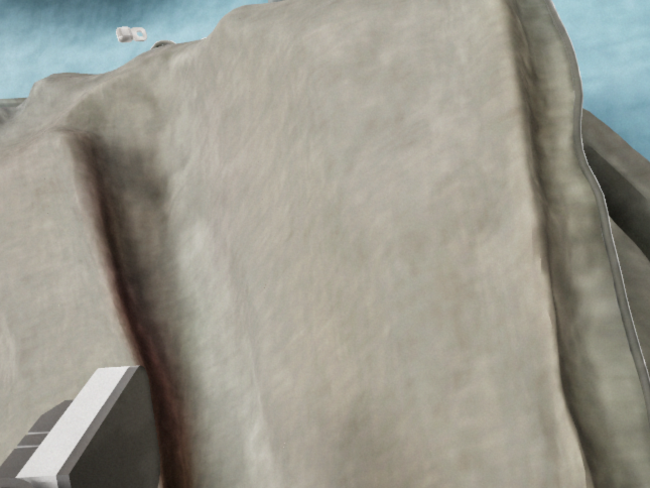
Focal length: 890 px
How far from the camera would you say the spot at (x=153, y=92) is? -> Around 27.2 cm
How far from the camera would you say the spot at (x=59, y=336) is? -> Around 24.8 cm
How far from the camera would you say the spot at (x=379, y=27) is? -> Around 18.1 cm
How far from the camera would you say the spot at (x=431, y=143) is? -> Around 15.7 cm
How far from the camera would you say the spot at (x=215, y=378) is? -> Around 23.9 cm
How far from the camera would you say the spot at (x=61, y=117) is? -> Around 27.6 cm
